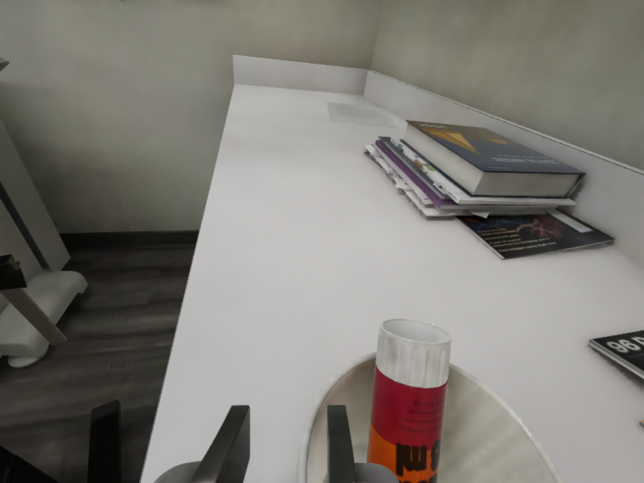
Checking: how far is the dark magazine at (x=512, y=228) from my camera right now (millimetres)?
424
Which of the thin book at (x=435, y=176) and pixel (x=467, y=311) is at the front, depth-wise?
pixel (x=467, y=311)
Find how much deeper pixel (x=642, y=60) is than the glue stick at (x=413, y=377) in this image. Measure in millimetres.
290
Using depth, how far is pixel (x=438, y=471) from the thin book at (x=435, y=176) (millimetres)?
421
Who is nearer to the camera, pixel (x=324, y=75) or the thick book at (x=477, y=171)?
thick book at (x=477, y=171)
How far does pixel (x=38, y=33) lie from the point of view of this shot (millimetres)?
1010
